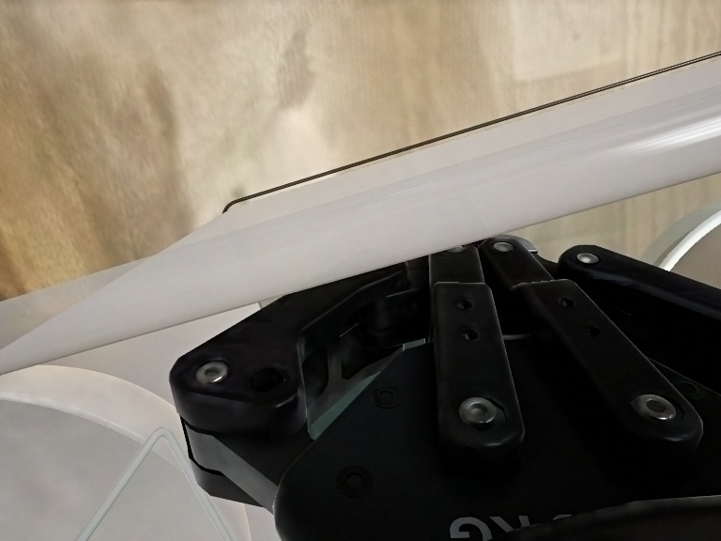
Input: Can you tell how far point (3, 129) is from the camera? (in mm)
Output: About 163 mm.
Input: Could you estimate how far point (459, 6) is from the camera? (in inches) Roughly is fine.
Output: I'd estimate 6 in.
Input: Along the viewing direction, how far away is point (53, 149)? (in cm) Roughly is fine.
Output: Estimated at 17 cm.
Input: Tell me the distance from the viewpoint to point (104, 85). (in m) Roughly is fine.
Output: Looks like 0.16 m.
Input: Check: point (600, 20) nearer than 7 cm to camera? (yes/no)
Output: no
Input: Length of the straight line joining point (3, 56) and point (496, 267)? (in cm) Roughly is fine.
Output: approx 16 cm
